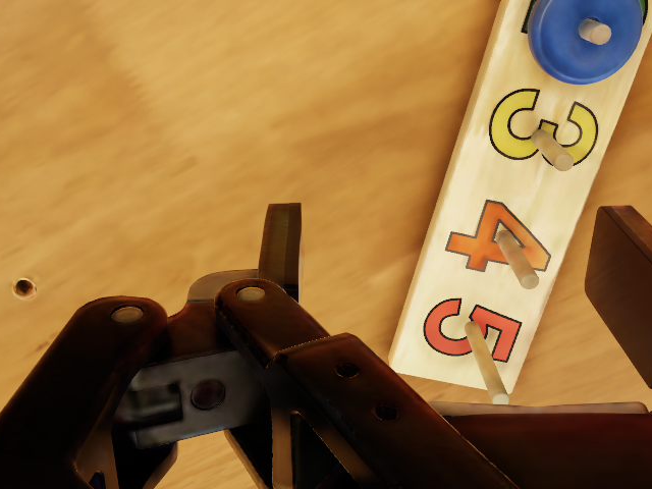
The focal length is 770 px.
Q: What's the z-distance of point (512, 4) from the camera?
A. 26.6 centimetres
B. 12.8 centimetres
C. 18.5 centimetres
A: A
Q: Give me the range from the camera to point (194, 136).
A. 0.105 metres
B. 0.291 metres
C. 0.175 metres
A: B
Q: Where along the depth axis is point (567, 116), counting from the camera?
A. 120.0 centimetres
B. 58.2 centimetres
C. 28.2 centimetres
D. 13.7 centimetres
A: C
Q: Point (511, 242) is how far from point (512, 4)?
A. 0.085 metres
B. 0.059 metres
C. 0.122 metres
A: A
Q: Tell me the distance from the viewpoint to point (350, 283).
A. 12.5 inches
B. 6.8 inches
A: A
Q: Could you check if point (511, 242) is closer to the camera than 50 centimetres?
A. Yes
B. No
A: A
